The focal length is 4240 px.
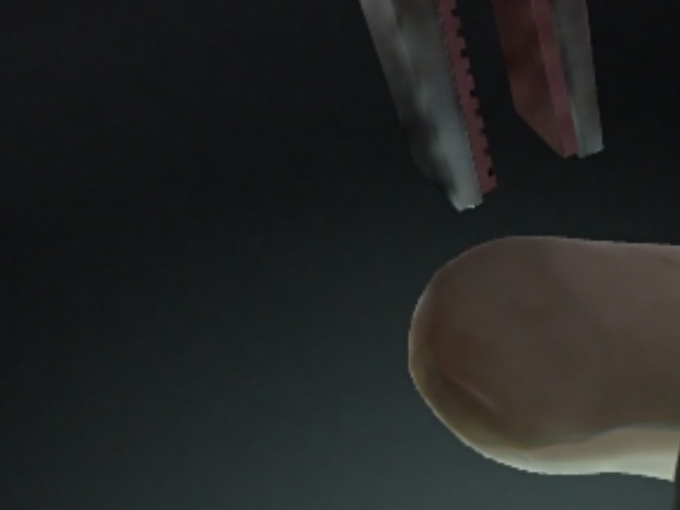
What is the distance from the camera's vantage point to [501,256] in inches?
26.54

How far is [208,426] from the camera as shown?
2.746ft

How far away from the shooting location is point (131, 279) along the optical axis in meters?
0.856

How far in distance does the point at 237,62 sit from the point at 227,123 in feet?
0.053

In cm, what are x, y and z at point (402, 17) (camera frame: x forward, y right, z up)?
(69.2, 1.0, 3.9)

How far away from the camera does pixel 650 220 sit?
33.95 inches

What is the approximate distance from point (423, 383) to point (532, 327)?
1.9cm

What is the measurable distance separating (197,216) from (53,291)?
0.110ft

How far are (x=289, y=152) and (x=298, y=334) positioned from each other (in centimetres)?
4.4

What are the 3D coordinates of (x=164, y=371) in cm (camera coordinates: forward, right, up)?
(84.4, -3.5, -2.3)

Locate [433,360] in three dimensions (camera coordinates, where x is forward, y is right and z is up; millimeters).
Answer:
(663, 15, -16)

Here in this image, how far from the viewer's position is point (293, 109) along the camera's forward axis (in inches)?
34.58

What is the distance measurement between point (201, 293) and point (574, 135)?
0.502ft

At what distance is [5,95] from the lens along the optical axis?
88.4 centimetres

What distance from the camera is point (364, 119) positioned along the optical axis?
2.876 feet

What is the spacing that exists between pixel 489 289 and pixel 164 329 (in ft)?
0.624

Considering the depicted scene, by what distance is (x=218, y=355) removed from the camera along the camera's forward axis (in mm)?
846

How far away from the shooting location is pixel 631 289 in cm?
67.3
